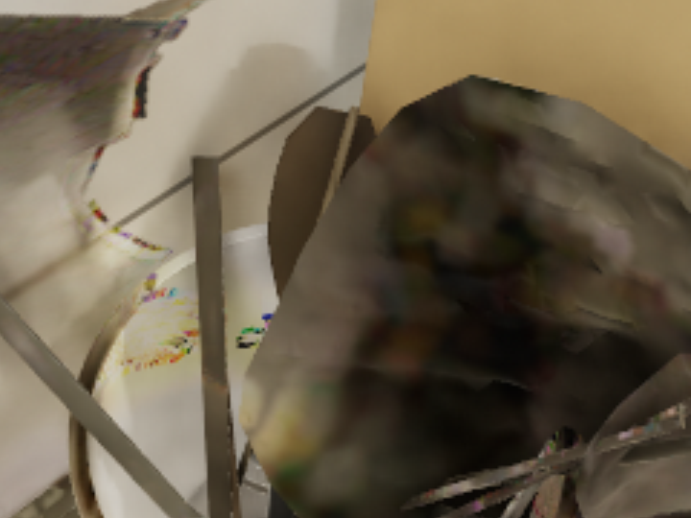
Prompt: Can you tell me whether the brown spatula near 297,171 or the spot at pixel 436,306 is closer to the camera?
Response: the spot at pixel 436,306

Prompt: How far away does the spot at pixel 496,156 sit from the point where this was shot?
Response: around 27.5 centimeters

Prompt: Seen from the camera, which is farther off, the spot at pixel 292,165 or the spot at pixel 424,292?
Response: the spot at pixel 292,165

